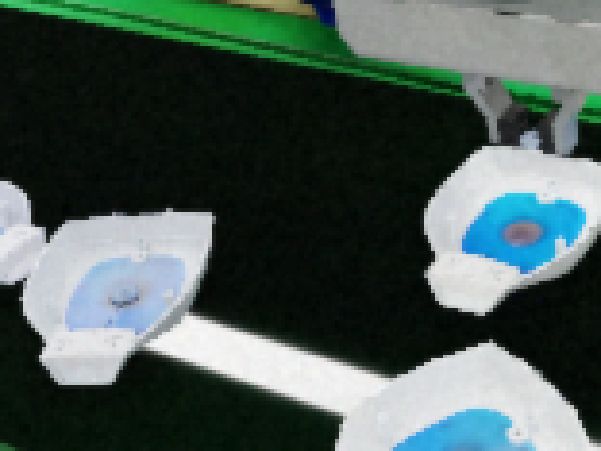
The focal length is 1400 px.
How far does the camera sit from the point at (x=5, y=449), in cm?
67.5
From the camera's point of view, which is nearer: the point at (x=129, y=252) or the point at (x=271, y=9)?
point at (x=129, y=252)
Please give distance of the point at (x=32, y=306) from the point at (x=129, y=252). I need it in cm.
6.6
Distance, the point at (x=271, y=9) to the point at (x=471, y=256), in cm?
34.8
